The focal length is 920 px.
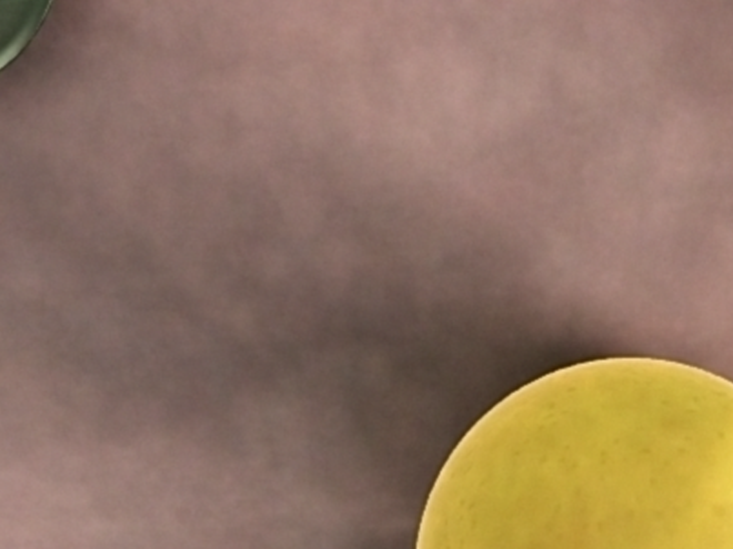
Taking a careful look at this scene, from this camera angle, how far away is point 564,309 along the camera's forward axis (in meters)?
0.19

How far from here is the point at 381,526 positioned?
215mm

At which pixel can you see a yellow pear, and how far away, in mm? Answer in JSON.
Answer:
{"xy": [648, 537], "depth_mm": 130}

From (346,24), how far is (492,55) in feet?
0.09

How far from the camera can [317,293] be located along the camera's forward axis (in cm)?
20.1

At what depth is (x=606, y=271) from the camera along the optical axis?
18.7 centimetres

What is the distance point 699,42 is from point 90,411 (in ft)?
0.49

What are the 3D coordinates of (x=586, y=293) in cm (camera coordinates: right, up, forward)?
(4.6, -0.4, 19.0)

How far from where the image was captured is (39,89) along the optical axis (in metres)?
0.20

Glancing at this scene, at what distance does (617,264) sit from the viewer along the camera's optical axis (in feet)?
0.61

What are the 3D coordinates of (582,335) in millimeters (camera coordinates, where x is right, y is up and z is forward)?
(46, -13, 192)

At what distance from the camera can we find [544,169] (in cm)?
18.5

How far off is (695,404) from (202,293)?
4.19 inches

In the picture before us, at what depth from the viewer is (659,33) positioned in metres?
0.17
